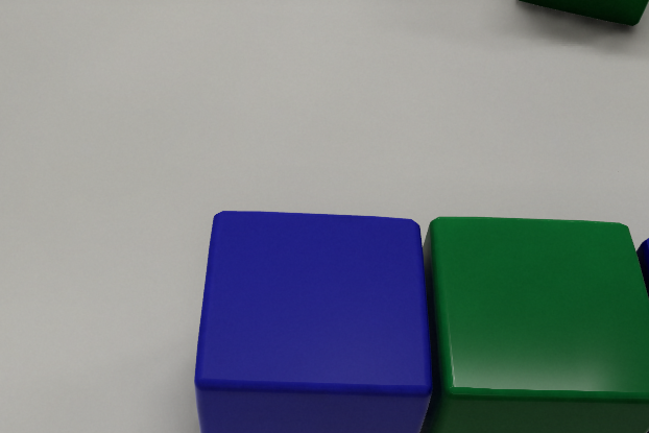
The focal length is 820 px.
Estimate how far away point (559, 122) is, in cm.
29.1
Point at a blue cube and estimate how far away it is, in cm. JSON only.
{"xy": [341, 363], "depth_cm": 17.2}
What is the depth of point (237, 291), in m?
0.181
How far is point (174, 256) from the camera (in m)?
0.248
